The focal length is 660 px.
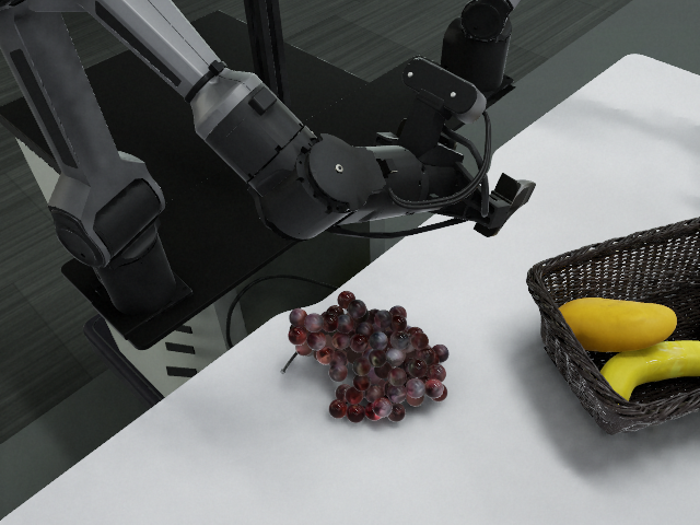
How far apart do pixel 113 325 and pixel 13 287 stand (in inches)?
50.76

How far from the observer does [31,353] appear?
5.422 ft

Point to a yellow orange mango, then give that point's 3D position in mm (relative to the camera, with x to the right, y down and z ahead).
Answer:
[607, 317], at (250, 54, 637)

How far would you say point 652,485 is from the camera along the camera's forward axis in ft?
1.949

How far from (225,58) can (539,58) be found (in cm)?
176.3

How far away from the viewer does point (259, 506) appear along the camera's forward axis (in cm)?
59.3

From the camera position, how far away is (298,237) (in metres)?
0.474

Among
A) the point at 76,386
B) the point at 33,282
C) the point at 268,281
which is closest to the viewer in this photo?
the point at 268,281

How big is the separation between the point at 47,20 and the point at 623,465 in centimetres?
62.1

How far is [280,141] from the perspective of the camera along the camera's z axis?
1.425 feet

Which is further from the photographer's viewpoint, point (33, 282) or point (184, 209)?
point (33, 282)

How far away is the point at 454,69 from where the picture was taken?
3.290 feet

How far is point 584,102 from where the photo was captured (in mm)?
1018

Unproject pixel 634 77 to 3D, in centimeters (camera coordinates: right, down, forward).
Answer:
(46.2, -30.0, 106.2)

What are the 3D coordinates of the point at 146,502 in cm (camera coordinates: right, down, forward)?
(-18.7, 22.0, 60.0)

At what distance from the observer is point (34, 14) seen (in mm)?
487

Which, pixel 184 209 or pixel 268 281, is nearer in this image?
pixel 184 209

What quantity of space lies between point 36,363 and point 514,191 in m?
1.461
